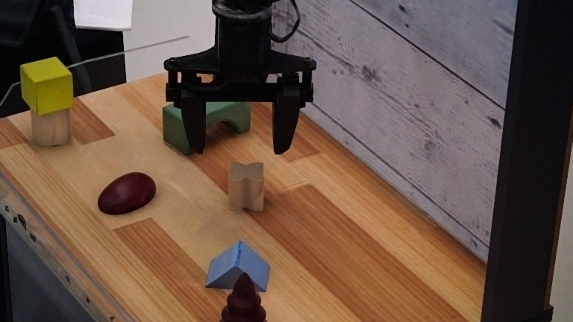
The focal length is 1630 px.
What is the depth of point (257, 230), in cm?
112.3
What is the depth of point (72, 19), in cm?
145.0
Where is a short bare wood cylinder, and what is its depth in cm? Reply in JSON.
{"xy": [59, 127], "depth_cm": 120.0}
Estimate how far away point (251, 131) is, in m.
1.231
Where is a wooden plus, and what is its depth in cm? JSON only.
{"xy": [242, 179], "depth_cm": 113.0}
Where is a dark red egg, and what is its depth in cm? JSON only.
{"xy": [127, 188], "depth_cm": 113.8}
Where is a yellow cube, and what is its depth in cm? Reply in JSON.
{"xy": [47, 83], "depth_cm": 117.3}
